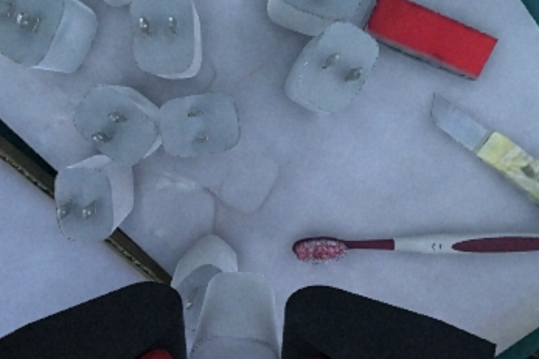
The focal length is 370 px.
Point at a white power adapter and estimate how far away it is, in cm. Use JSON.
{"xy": [221, 353], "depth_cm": 11.7}
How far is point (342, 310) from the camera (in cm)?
11.3
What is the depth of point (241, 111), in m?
0.232
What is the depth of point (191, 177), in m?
0.241
